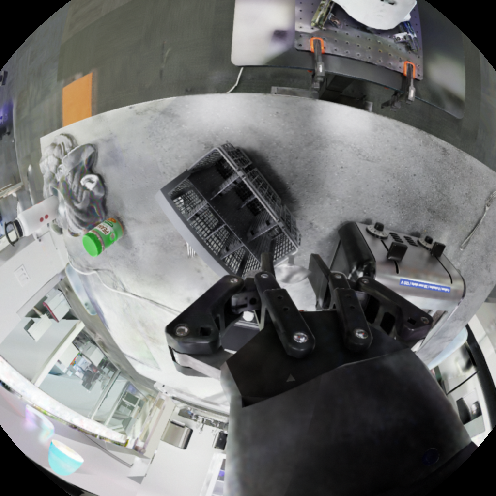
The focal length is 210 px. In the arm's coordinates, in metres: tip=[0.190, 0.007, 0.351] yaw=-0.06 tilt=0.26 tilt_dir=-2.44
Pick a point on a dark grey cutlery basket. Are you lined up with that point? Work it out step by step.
Dark grey cutlery basket: pixel (238, 216)
Going straight down, the gripper lands at: (294, 184)
Error right in the picture ≈ -0.100 m
Error up in the picture ≈ -0.057 m
Picture right, in the arm's axes = (cos(yaw), sin(yaw)) = (cos(-0.06), sin(-0.06)) = (0.998, -0.060)
Picture up, in the arm's axes = (-sin(yaw), cos(yaw)) = (0.060, 0.998)
Move = error right × picture right + error up × picture up = -0.100 × (0.998, -0.060) + (-0.057) × (0.060, 0.998) = (-0.103, -0.051) m
Goal = tip + move = (0.190, 0.007) + (-0.103, -0.051) = (0.087, -0.044) m
Distance to move = √((-0.103)² + (-0.051)²) = 0.115 m
Lined up (within 0.02 m)? 0.115 ≥ 0.02, so no
